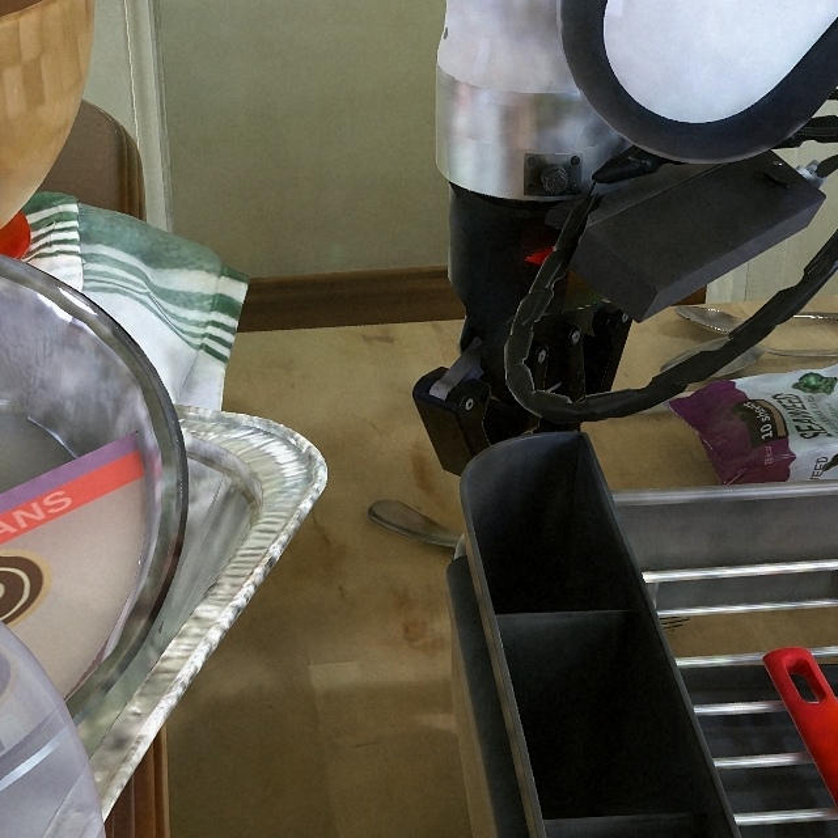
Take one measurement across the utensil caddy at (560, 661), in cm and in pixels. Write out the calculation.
True size: about 6.9 cm
Opposite edges: (464, 697), (661, 624)
Size in the image = sqrt((661 - 464)^2 + (697 - 624)^2) = 210 px
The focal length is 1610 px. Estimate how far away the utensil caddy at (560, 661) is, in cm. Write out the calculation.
Depth = focal length * true size / size in the image = 1610 * 6.9 / 210 = 52.9 cm
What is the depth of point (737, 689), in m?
0.673
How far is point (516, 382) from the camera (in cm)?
59.1
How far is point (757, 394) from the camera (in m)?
0.891
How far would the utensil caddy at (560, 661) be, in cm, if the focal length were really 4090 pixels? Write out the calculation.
Depth = focal length * true size / size in the image = 4090 * 6.9 / 210 = 134.4 cm
